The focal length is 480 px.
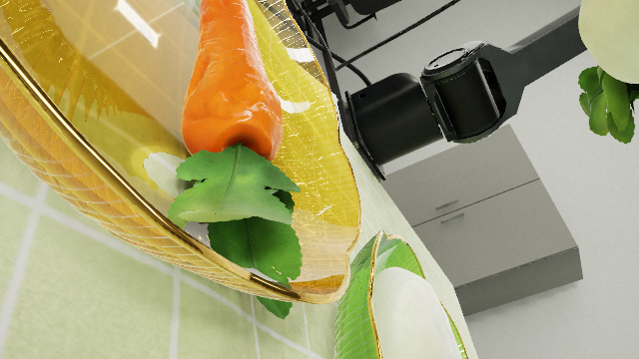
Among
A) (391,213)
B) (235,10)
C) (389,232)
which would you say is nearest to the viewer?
(235,10)

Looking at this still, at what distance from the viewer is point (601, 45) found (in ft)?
0.636

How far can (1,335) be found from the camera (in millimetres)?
97

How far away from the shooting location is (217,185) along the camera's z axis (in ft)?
0.532

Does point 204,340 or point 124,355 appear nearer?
point 124,355

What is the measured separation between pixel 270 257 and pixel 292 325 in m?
0.054

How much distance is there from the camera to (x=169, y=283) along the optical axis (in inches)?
5.75

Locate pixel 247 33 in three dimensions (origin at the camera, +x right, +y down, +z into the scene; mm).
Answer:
(-32, -64, 213)

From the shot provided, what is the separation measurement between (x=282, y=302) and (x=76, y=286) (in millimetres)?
72

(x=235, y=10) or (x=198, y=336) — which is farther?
(x=235, y=10)

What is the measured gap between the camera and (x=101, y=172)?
8.4cm

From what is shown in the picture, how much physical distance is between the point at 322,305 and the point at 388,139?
1.047 feet

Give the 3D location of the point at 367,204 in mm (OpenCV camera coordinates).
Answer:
(46, 24, 460)

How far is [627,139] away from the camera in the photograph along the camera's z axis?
25.9cm

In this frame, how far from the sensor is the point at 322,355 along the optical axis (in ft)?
0.766

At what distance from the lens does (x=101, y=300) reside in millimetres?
122

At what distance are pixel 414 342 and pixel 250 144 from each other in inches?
5.30
